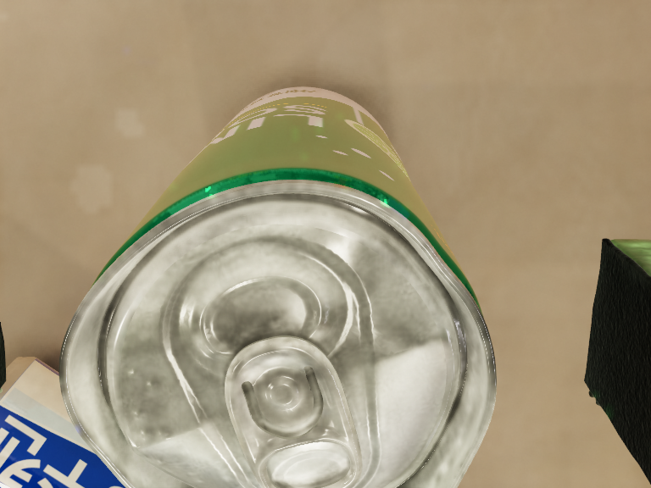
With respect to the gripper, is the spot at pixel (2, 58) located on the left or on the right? left
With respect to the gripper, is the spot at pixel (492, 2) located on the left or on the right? right
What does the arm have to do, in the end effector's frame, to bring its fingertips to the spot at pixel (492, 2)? right: 50 mm; up: 43 mm; forward: 104 mm
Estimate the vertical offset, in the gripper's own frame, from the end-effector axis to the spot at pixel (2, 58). up: 29 mm
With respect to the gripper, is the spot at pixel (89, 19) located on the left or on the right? left
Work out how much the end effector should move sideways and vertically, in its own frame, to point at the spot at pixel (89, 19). left: 60 mm; up: 39 mm
